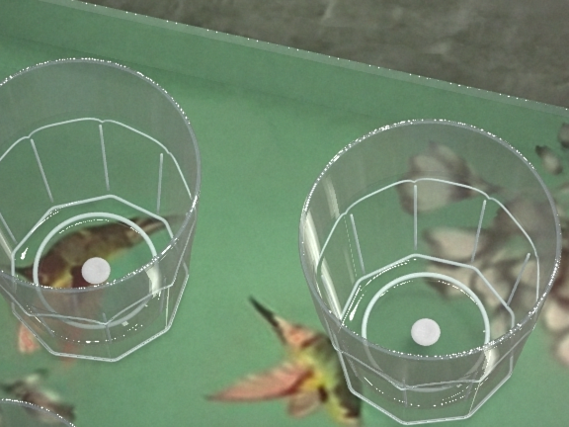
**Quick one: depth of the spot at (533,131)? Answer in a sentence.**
The camera is separated from the spot at (533,131) by 95.1 centimetres.

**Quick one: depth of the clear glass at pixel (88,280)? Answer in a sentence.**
The camera is separated from the clear glass at pixel (88,280) by 93.2 centimetres.

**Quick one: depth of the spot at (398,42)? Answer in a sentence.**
The camera is separated from the spot at (398,42) by 98.1 centimetres.

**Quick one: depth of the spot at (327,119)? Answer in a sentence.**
The camera is separated from the spot at (327,119) by 96.4 centimetres.

